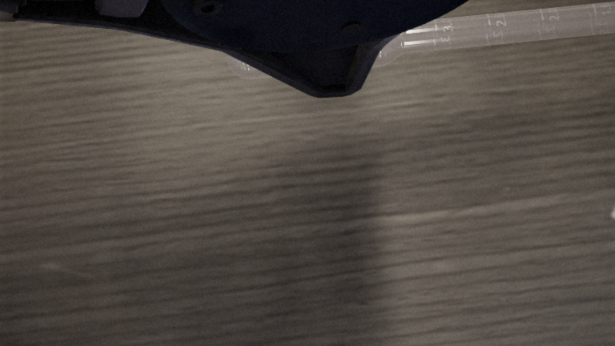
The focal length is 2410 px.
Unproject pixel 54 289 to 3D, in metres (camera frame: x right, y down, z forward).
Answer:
(-0.060, 0.028, 0.571)

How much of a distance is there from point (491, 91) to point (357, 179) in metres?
0.041

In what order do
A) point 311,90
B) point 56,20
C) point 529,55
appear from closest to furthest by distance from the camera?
point 56,20, point 311,90, point 529,55

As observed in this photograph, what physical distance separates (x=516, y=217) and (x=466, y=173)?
17 millimetres

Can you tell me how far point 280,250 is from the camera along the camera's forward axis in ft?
1.880

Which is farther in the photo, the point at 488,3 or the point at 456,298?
the point at 488,3

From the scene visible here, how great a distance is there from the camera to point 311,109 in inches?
23.33

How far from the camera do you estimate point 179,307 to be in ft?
1.860

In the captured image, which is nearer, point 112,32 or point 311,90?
point 311,90

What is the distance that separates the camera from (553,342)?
0.558 m

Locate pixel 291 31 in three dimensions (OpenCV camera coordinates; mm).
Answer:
(-3, -22, 373)

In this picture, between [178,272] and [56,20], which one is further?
[178,272]

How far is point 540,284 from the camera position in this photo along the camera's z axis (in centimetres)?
56.5

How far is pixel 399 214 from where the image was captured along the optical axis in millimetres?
576

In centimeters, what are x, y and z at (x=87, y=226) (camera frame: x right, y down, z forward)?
(-5.3, 1.3, 57.9)

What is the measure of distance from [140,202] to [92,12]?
0.334 ft

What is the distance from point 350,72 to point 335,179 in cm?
4.0

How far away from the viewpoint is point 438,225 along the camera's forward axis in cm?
57.4

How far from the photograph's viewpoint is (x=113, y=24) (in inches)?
19.31

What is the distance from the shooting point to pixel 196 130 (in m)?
0.591

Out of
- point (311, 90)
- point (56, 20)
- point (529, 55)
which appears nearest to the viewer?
point (56, 20)

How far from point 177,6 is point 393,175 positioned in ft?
0.744

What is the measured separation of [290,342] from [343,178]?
0.149ft
